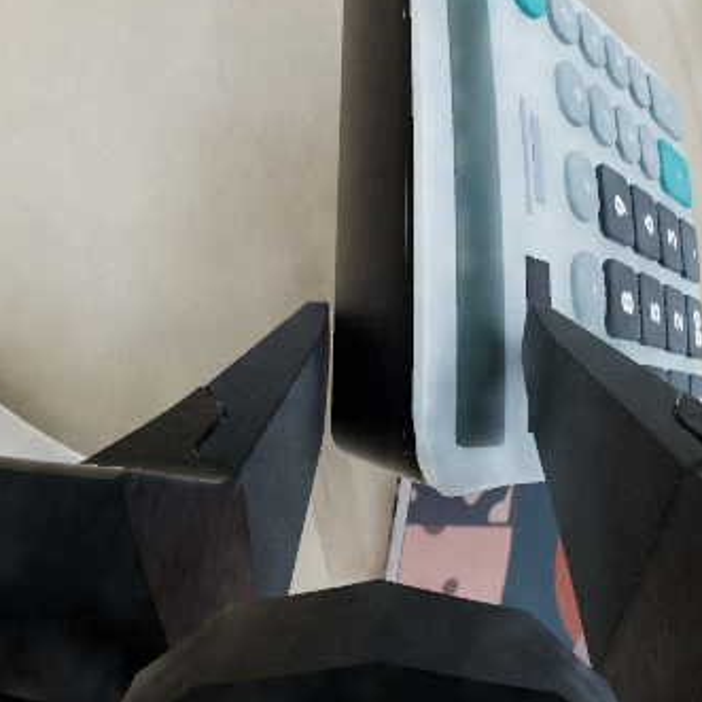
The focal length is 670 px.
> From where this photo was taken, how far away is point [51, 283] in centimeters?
15.5
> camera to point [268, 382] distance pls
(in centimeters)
7.8
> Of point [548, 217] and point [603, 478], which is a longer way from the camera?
point [548, 217]
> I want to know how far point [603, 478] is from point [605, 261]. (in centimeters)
7.4
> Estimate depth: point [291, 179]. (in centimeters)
18.3
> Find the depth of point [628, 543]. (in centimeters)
7.1
